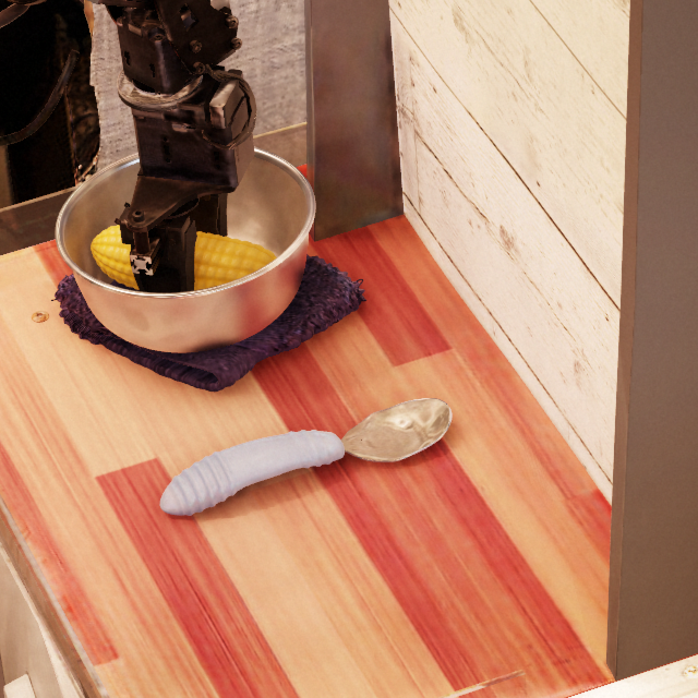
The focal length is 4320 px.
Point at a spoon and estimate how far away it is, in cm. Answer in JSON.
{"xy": [182, 493], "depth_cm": 187.2}
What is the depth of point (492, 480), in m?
1.876
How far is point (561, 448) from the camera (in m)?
1.888
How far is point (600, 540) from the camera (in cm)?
183.9
